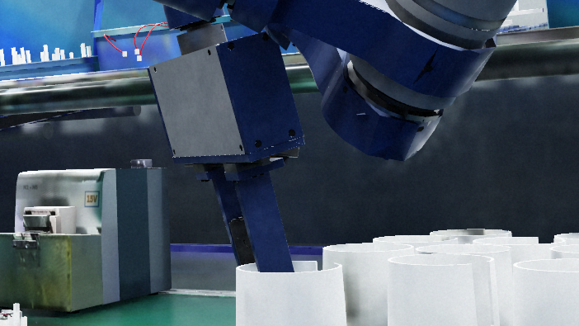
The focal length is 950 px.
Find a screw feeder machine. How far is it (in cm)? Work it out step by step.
Position in the image: (124, 210)
Endpoints: (73, 170), (78, 312)
Size in pixels = sqrt((78 - 73)^2 + (312 - 170)^2) = 142 px
Real size: about 15.9 cm
Distance from the camera = focal length * real size / size in pixels = 950 * 15.9 / 142 = 106.4 cm
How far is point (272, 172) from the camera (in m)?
1.94
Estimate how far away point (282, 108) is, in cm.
64.7
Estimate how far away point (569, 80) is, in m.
1.65
